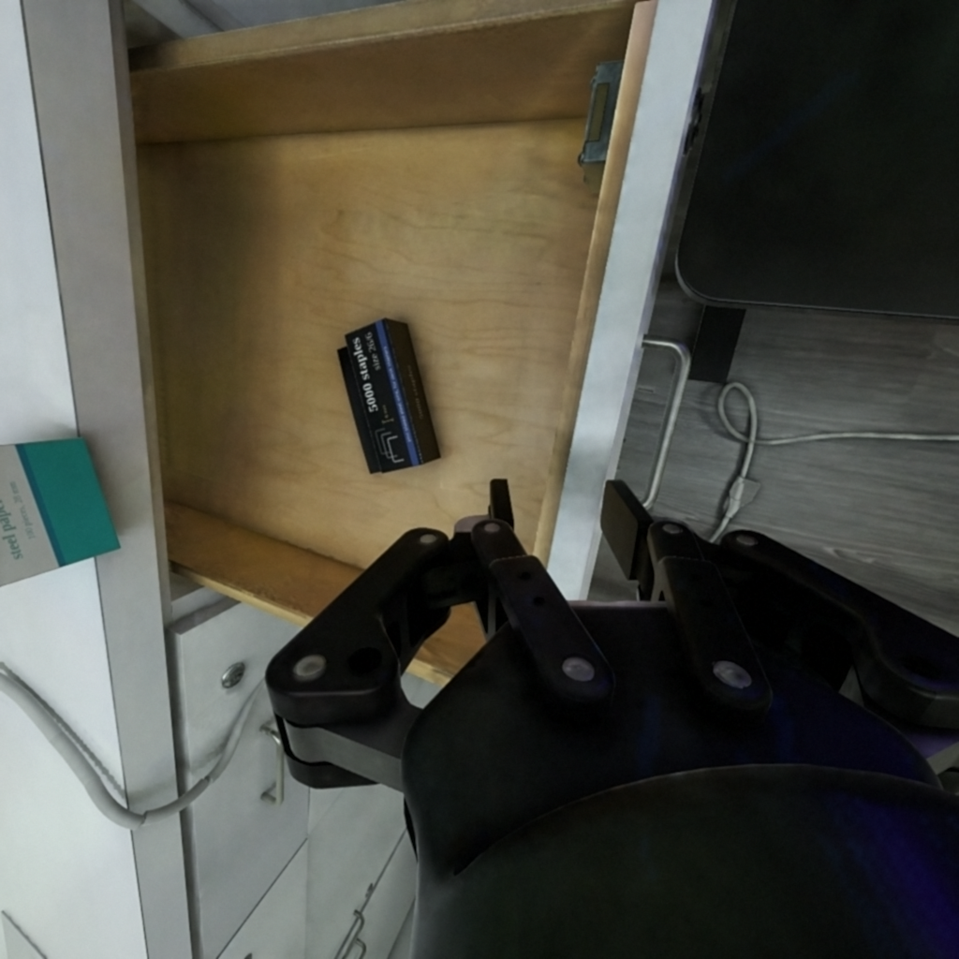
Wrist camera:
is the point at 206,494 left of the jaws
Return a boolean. true
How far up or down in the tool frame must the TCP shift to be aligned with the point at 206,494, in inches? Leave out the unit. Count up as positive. -4.9
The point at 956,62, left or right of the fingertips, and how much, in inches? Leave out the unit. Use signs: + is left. -5.3
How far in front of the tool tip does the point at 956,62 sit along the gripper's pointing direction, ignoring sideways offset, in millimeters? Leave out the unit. 39
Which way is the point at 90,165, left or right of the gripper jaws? left
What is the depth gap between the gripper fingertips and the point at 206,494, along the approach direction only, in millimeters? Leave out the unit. 262
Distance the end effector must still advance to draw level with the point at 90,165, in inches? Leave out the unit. 5.1
